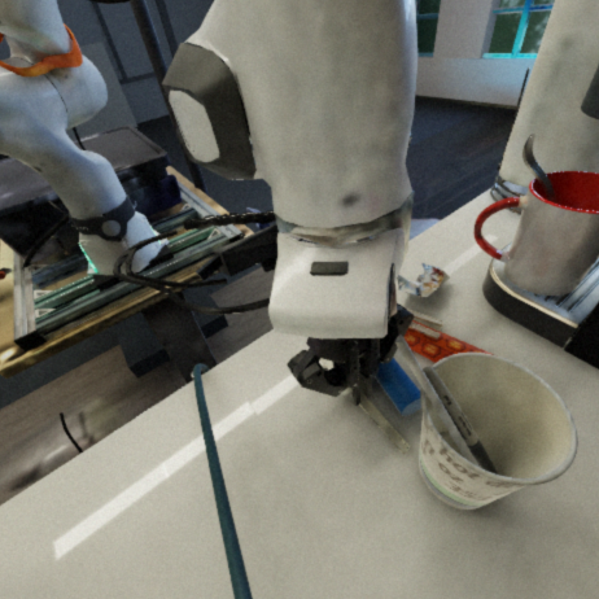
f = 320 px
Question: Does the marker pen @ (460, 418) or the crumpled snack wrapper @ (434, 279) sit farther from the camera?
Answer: That would be the crumpled snack wrapper.

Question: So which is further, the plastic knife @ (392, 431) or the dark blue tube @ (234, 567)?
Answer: The plastic knife sits farther back.

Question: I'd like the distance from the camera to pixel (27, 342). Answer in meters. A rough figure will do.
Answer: I'd say 0.62 metres.

